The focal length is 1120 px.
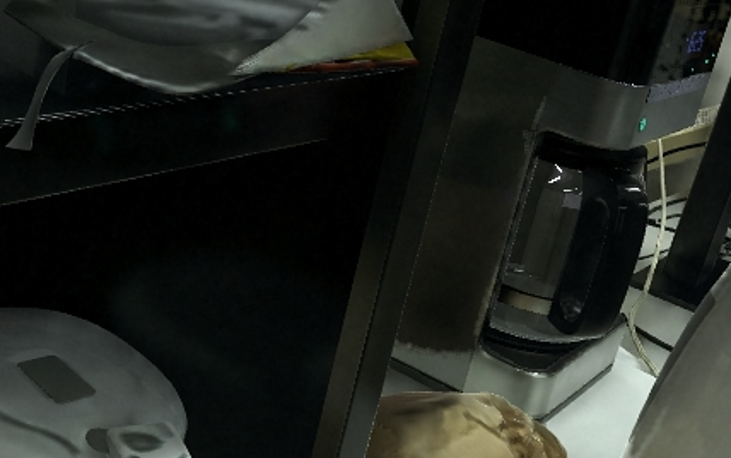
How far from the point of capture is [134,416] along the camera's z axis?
21.28 inches

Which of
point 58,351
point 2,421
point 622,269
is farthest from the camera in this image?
point 622,269

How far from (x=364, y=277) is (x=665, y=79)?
385 millimetres

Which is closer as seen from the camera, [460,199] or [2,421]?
[2,421]

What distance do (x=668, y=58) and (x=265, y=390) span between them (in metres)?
0.387

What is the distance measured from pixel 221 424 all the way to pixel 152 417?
0.067m

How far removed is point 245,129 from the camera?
0.415 meters

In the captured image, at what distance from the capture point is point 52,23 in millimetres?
336

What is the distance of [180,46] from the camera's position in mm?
384

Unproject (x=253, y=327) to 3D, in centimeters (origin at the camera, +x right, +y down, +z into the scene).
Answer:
(-5.8, 5.1, 58.0)

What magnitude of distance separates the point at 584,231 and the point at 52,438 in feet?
1.531

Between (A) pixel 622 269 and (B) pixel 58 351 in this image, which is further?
(A) pixel 622 269

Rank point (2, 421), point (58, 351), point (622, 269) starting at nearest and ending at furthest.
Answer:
point (2, 421), point (58, 351), point (622, 269)

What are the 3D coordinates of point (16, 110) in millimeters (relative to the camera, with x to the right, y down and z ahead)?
(-105, -35, 337)

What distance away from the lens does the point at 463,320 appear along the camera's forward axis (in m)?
0.851

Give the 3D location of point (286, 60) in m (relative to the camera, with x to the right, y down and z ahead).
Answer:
(-0.028, -0.060, 0.400)

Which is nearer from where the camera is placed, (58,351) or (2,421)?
(2,421)

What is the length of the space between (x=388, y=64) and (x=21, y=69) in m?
0.141

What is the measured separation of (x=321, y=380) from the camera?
558mm

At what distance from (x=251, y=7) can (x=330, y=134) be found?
0.247ft

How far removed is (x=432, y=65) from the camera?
1.506 ft

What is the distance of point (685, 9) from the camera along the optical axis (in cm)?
77.3

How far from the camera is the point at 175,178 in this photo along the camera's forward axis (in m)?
0.594
